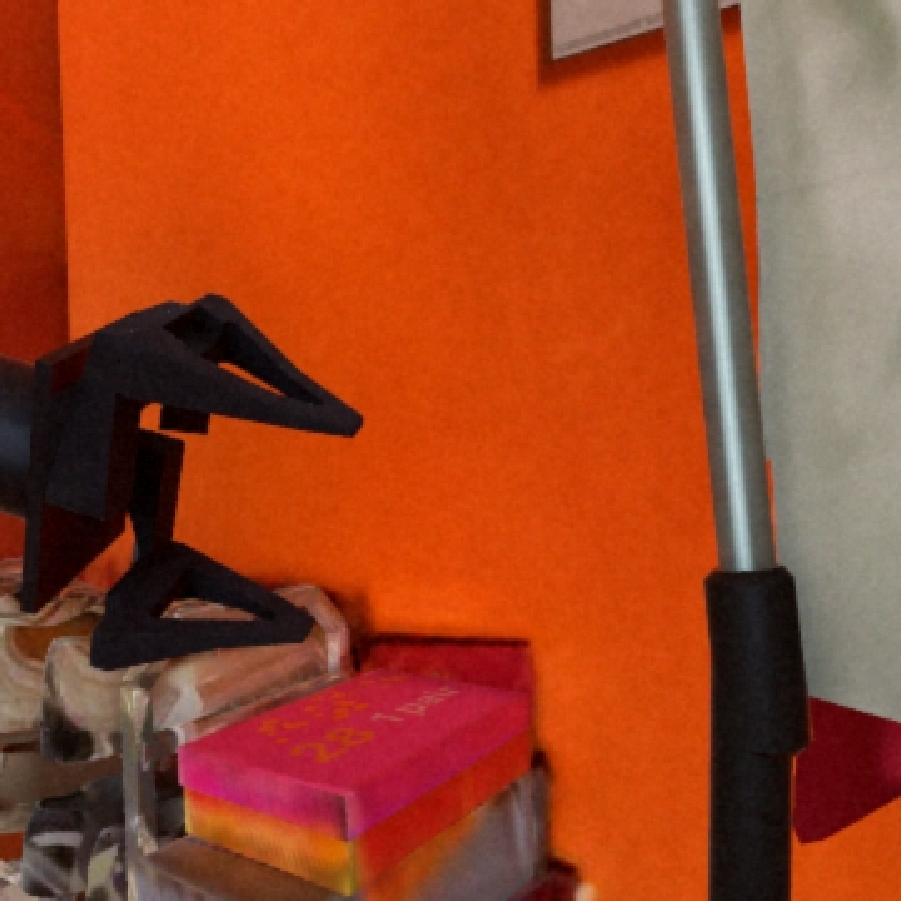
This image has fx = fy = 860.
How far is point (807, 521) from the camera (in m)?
0.231
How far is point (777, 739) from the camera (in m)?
0.230
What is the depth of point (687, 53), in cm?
23.9
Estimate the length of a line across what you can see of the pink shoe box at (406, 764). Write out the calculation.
Physical span ~ 26.5 cm
Edges: (210, 841), (530, 717)
Apparent span = sqrt((530 - 210)**2 + (841 - 717)**2) = 343 px
